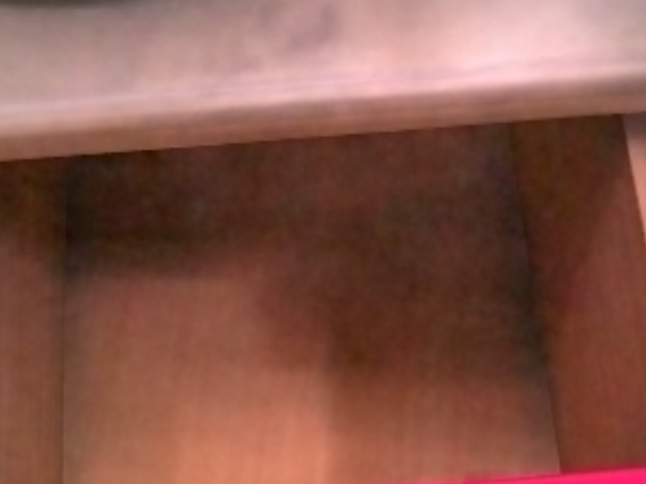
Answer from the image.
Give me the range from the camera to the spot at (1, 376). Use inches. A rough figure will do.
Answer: About 7 in.
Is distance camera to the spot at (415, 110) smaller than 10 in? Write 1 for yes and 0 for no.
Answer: 1
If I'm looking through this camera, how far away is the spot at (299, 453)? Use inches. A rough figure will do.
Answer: About 9 in.
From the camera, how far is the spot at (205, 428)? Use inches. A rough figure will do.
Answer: About 9 in.
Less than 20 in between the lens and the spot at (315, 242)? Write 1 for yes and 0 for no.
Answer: 1
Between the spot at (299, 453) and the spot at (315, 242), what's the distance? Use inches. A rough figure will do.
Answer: About 2 in.
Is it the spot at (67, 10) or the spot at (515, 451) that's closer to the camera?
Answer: The spot at (67, 10).
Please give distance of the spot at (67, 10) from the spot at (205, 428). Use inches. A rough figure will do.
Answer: About 4 in.
